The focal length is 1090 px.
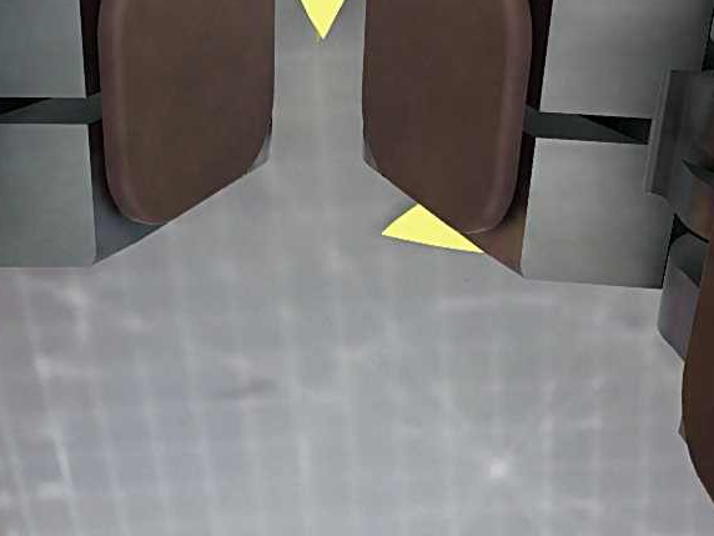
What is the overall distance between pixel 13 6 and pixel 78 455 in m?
0.143

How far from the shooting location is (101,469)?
226 mm

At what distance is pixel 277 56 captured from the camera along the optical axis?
0.189 meters

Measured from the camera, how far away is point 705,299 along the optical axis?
0.078m

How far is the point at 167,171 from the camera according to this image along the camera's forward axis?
114mm

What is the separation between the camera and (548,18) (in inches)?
3.97

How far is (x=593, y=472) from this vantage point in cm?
22.7

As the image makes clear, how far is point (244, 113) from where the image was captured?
0.414 feet

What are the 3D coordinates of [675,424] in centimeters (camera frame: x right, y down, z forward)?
(6.4, 3.2, 22.2)

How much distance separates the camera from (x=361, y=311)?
0.689 ft

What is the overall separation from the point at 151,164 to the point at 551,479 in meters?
0.143

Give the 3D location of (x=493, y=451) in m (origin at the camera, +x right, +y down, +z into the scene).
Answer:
(0.028, 0.038, 0.225)

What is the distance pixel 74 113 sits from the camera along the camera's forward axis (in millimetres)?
106

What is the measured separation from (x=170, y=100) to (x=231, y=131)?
0.56 inches

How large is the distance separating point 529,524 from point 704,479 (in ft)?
0.525

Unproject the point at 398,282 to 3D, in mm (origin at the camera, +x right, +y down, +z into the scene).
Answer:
(8, 3, 208)
